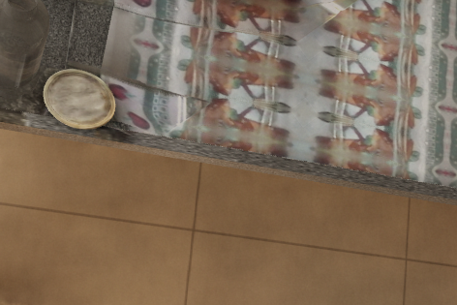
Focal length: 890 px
need width of the round cream-white disc
In m, please. Format: JSON
=> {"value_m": 0.10}
